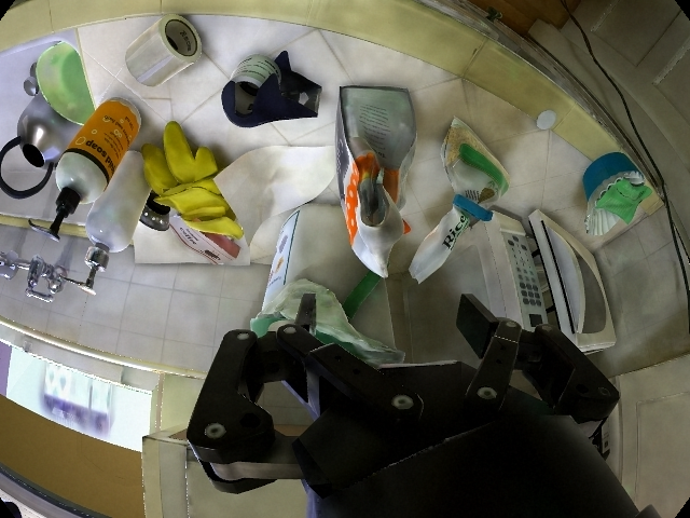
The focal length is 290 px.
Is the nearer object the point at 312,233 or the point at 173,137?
the point at 173,137

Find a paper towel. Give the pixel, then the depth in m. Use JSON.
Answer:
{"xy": [271, 193], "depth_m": 0.415}

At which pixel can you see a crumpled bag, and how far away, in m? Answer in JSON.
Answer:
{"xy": [380, 118], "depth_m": 0.240}

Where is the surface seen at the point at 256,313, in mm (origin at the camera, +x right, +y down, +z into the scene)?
(-187, 114, 581)

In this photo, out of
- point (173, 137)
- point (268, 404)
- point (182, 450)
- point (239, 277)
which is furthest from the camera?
point (239, 277)

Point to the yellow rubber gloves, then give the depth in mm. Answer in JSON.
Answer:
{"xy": [215, 212], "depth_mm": 412}

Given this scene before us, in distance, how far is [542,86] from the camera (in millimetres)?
233

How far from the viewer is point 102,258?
267 millimetres

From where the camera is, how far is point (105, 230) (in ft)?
0.867

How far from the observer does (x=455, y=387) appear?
83 mm

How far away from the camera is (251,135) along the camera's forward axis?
32.0cm

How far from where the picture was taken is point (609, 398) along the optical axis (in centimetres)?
6.0

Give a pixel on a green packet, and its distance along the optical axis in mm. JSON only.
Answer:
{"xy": [621, 195], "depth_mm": 299}

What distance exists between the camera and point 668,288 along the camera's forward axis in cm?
35.0

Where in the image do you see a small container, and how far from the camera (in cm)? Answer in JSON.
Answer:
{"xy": [259, 110], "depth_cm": 23.4}

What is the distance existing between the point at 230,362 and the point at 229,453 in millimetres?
35

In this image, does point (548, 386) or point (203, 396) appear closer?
point (203, 396)

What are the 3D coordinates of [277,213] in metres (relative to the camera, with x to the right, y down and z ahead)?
(-0.111, -0.075, 0.461)

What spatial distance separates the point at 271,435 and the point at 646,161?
35.79 inches

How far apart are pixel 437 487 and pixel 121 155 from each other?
377 mm

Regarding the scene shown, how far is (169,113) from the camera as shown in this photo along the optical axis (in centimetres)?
27.4

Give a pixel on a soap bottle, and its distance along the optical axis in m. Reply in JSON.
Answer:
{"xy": [88, 161], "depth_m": 0.197}

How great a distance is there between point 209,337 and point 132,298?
0.663ft
